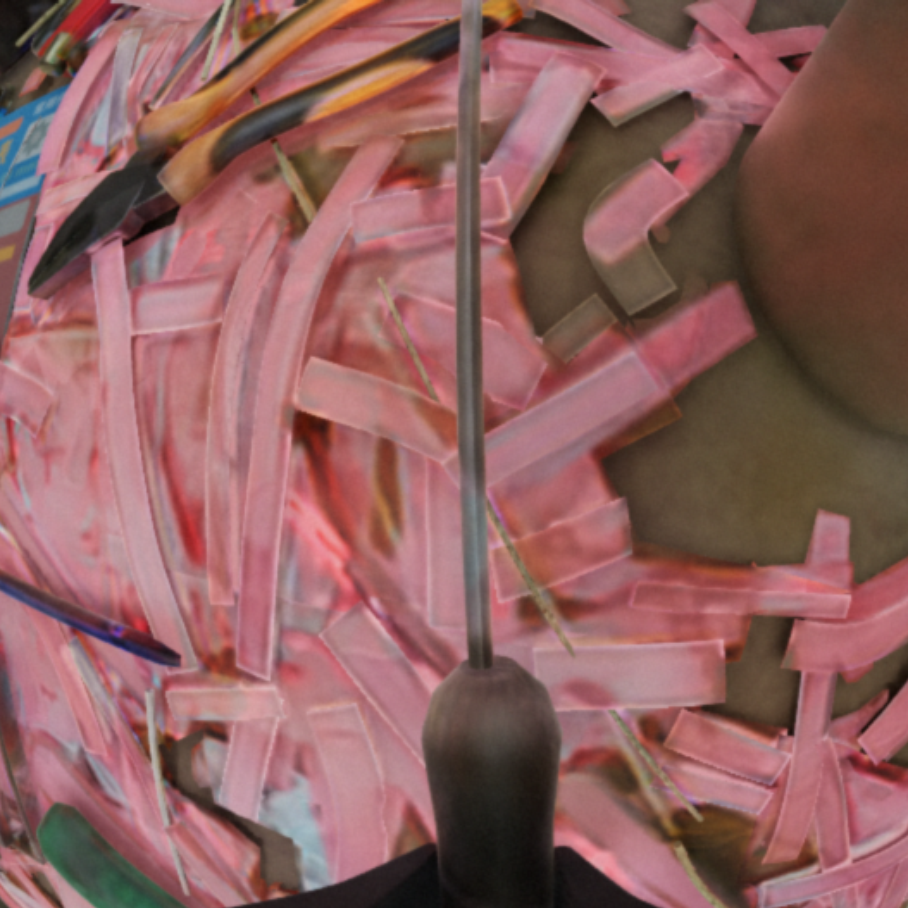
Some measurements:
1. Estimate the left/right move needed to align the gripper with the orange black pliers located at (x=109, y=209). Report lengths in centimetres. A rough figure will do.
14 left
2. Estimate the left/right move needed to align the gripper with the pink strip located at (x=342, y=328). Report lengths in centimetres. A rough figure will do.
5 left
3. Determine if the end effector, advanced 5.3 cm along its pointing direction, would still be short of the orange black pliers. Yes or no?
No
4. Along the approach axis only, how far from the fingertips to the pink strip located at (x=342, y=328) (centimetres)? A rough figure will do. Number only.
5
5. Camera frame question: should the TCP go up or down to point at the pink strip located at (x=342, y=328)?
up
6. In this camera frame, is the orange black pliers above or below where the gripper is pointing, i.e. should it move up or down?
up
